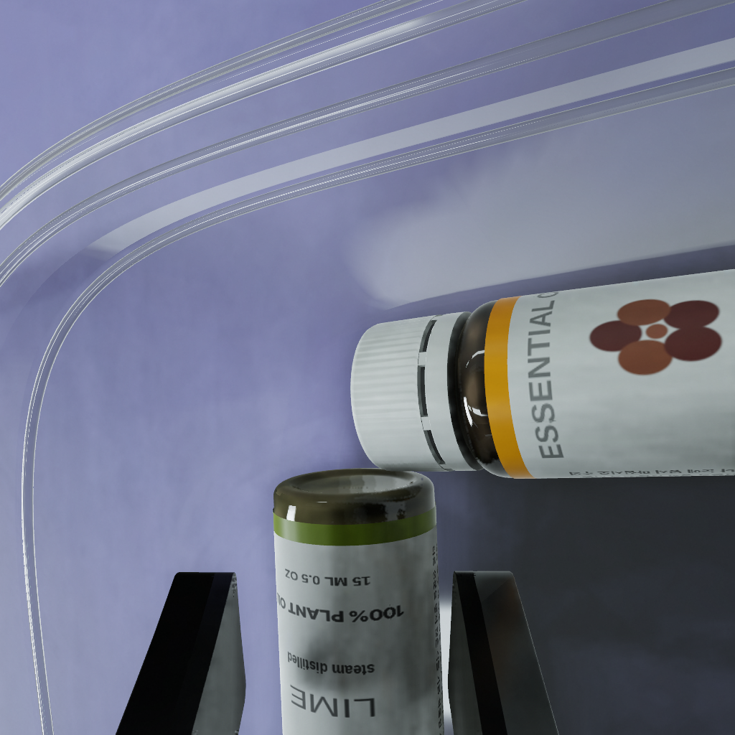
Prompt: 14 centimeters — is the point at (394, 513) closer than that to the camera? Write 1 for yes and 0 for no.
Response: 1

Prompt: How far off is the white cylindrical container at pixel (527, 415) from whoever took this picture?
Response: Approximately 8.5 centimeters.

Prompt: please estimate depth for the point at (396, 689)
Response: Approximately 9.8 centimeters.

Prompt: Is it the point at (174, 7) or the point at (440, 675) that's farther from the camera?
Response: The point at (174, 7) sits farther back.

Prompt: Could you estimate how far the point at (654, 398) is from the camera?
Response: About 7.8 centimeters from the camera.

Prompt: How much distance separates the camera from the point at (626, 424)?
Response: Its depth is about 8.0 centimeters.

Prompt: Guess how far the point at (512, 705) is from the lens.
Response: Maybe 7.4 centimeters.

